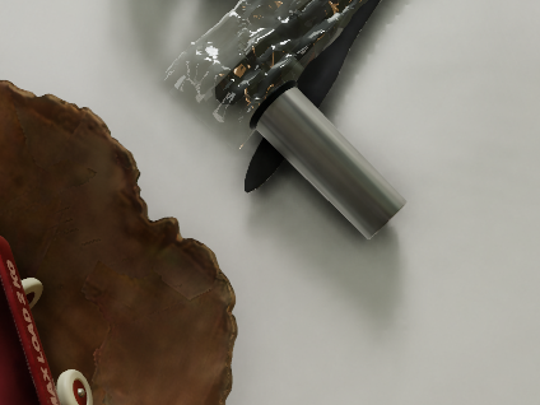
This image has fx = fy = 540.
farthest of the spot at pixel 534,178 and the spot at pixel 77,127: The spot at pixel 534,178
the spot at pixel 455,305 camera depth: 26.3 centimetres
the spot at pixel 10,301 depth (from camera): 20.5 centimetres
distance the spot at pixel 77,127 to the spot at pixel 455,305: 19.5 centimetres
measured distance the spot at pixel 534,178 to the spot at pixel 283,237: 13.7 centimetres
